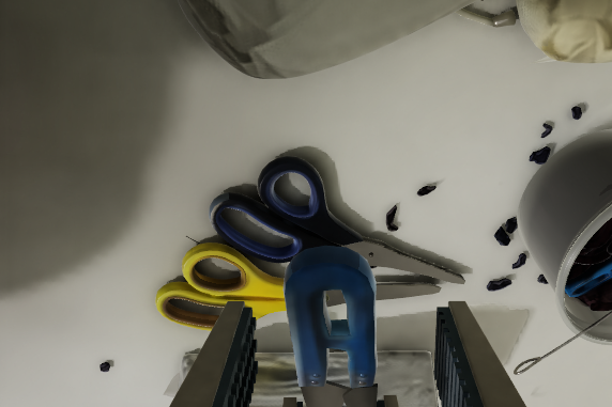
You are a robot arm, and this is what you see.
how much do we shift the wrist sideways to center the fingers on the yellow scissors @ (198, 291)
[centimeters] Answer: left by 10.0 centimeters
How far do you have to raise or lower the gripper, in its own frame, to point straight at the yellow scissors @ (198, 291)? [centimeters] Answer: down by 11.4 centimeters
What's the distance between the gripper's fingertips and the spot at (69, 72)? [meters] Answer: about 0.268 meters
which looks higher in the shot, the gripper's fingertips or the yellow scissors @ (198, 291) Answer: the yellow scissors @ (198, 291)
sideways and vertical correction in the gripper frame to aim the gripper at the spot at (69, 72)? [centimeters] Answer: left by 15.1 centimeters and up by 4.2 centimeters
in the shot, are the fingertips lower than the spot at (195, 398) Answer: no
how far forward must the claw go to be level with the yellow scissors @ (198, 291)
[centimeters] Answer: about 26.9 centimeters
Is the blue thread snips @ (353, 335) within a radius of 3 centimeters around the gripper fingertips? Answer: yes
